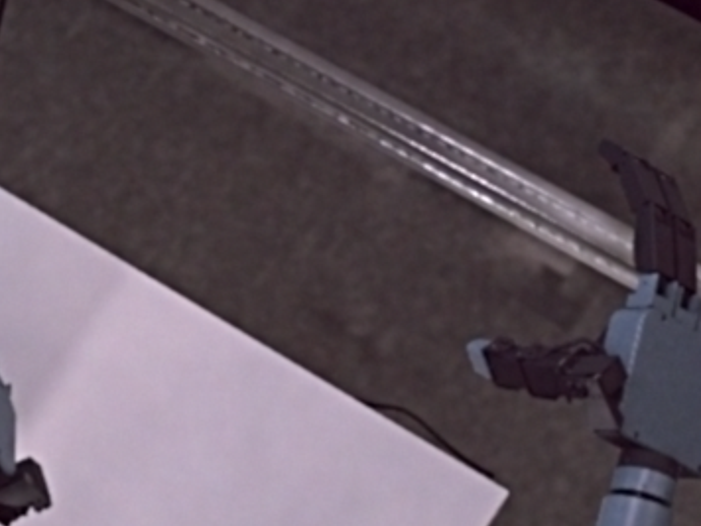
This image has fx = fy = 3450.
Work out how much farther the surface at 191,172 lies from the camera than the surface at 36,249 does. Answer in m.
The surface at 191,172 is farther by 0.77 m.
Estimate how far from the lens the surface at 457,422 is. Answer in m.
It's 3.30 m away.
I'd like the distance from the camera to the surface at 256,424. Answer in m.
Its depth is about 2.58 m.
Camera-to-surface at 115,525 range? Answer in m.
About 2.52 m from the camera.
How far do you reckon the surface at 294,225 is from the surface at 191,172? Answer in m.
Estimated: 0.11 m.
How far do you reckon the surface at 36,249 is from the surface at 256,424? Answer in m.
Just about 0.22 m.
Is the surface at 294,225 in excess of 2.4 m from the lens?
Yes.
